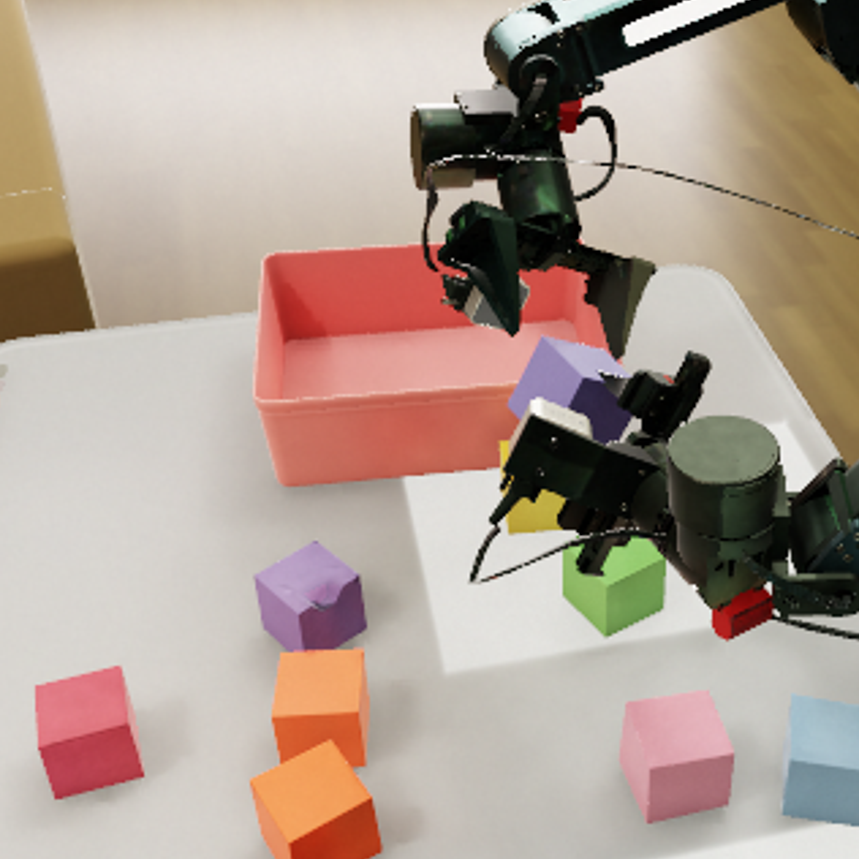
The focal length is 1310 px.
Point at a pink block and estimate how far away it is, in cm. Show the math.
Position in the image: (667, 784)
Endpoints: (663, 695), (689, 815)
Span in pixels = sqrt((689 - 663)**2 + (815 - 695)**2) = 123 px
Real span ~ 8.4 cm
Distance from the camera = focal length * real span / span in pixels = 1310 * 8.4 / 123 = 89.5 cm
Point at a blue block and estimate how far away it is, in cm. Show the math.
Position in the image: (838, 770)
Endpoints: (821, 820), (841, 701)
Span in pixels = sqrt((841 - 821)**2 + (820 - 701)**2) = 121 px
Real span ~ 8.2 cm
Distance from the camera = focal length * real span / span in pixels = 1310 * 8.2 / 121 = 88.8 cm
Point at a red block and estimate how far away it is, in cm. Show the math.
Position in the image: (72, 724)
Endpoints: (73, 677), (100, 788)
Span in pixels = sqrt((100 - 73)**2 + (788 - 677)**2) = 114 px
Real span ~ 7.9 cm
Distance from the camera = focal length * real span / span in pixels = 1310 * 7.9 / 114 = 90.8 cm
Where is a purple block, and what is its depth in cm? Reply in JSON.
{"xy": [305, 612], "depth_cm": 97.8}
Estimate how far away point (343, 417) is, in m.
1.132
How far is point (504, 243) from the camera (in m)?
0.918
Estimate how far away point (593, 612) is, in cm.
104.0
